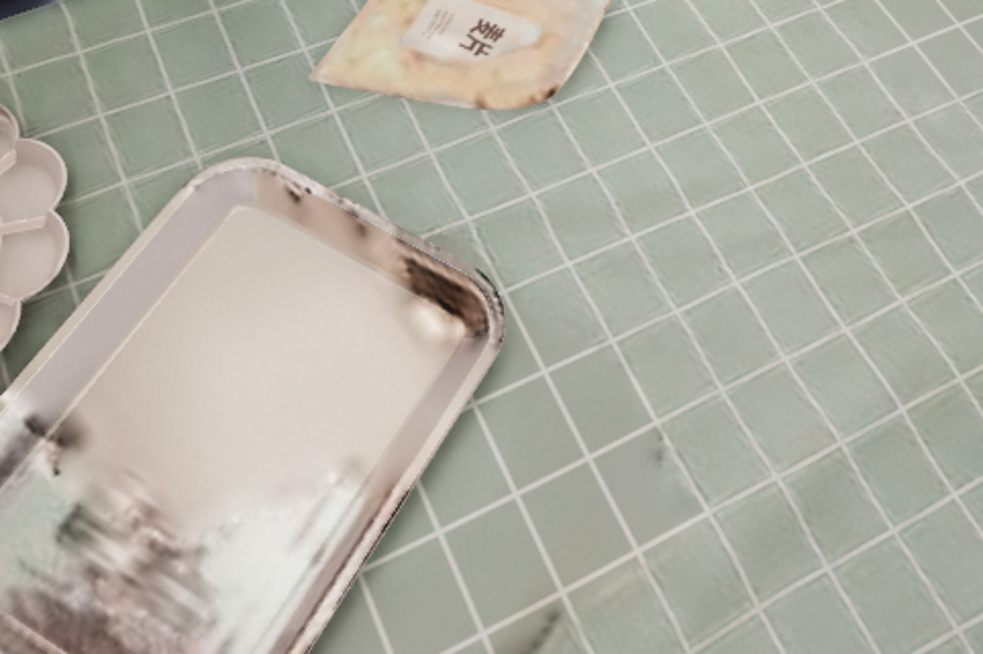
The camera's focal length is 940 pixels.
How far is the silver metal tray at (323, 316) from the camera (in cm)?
43.3
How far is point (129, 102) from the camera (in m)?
0.517
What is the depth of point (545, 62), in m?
0.540
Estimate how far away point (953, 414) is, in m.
0.472
